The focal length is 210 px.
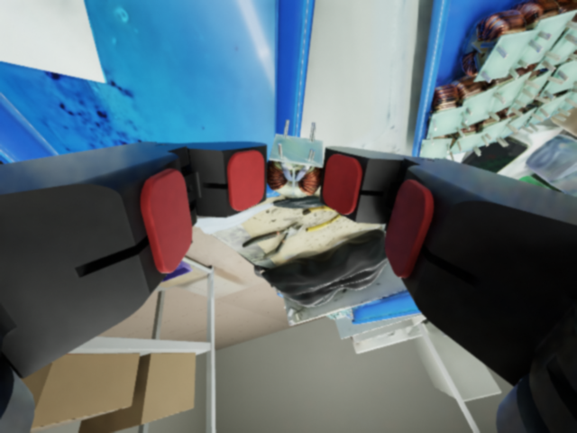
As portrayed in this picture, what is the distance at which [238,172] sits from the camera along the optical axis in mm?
117

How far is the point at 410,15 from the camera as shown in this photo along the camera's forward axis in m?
0.18

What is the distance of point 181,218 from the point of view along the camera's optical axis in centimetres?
8.1

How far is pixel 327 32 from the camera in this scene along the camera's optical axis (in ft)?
0.57

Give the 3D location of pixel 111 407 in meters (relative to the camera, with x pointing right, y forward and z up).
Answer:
(-0.785, 0.937, -0.845)

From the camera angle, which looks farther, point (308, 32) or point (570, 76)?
point (570, 76)

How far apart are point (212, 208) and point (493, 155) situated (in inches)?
16.86

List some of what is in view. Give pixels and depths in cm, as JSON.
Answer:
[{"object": "choke", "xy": [487, 45], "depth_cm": 17.5}, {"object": "black bag", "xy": [312, 279], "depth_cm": 43.2}, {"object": "copper coil", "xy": [291, 168], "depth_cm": 14.7}]

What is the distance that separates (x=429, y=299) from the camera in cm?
6.6

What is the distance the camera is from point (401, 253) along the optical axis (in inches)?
3.04

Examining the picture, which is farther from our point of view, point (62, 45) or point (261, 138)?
point (261, 138)

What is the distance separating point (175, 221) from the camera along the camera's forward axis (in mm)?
76

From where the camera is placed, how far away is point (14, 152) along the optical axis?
0.558ft

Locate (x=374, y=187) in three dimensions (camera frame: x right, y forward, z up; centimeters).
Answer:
(4.8, 11.7, 1.6)

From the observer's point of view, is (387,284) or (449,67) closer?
(449,67)

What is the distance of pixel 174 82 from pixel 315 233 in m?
0.32

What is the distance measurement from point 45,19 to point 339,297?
56.5cm
